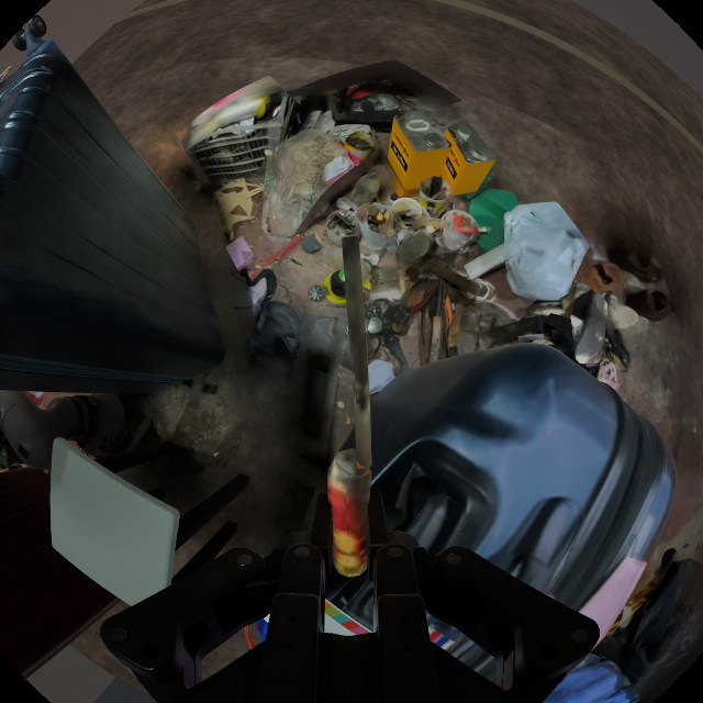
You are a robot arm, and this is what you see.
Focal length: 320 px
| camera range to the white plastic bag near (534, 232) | 68.9 centimetres |
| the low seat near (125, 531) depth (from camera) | 34.4 centimetres |
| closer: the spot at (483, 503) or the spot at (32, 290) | the spot at (483, 503) |
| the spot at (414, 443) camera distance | 20.1 centimetres |
